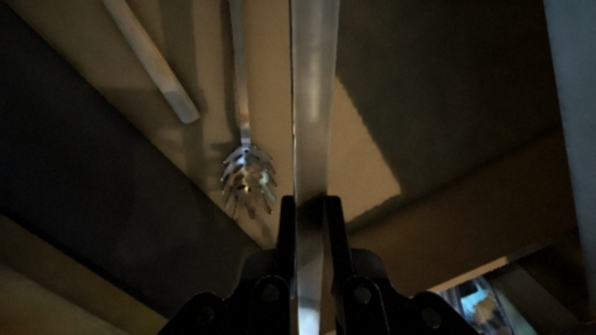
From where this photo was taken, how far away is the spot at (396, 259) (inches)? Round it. 11
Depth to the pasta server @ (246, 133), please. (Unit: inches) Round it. 9
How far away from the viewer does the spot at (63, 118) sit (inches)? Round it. 8
